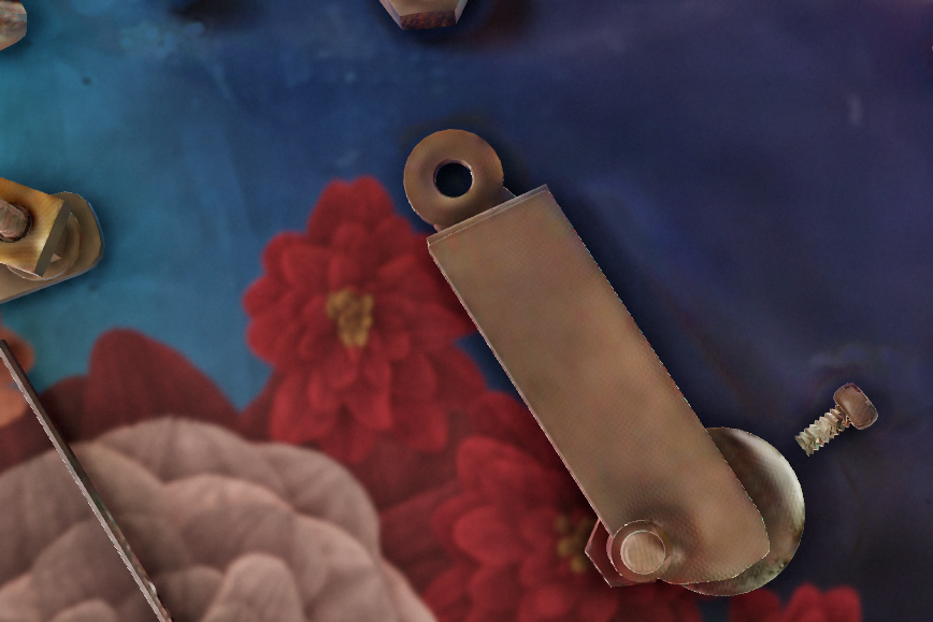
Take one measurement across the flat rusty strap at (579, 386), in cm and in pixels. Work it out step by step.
Actual size ≈ 9.3 cm
Opposite edges: (404, 186), (755, 588)
Size in pixels = sqrt((755 - 404)^2 + (588 - 186)^2) = 534 px
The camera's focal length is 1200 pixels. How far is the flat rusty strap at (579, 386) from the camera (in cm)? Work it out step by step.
Distance from the camera = focal length * actual size / size in pixels = 1200 * 9.3 / 534 = 20.9 cm
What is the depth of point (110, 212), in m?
0.22
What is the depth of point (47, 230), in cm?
19.9
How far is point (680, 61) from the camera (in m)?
0.22
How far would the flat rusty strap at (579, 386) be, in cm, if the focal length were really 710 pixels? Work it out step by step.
Distance from the camera = focal length * actual size / size in pixels = 710 * 9.3 / 534 = 12.4 cm
